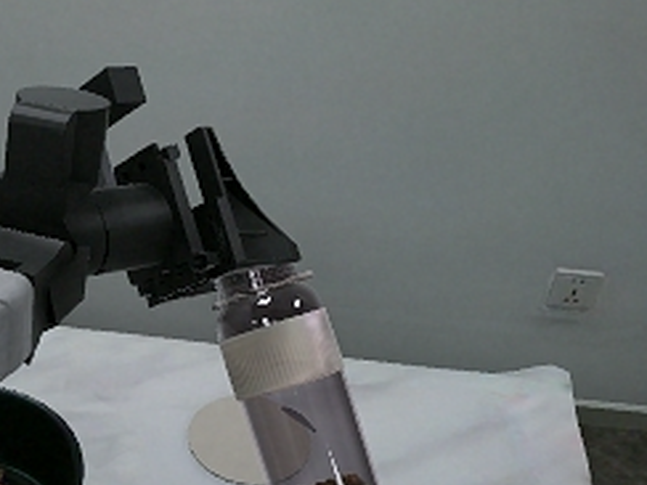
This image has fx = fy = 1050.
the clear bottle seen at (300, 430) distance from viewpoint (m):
0.72
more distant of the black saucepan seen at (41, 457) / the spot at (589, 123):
spot at (589, 123)
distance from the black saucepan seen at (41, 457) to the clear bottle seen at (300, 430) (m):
0.27
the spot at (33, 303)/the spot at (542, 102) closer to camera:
spot at (33, 303)
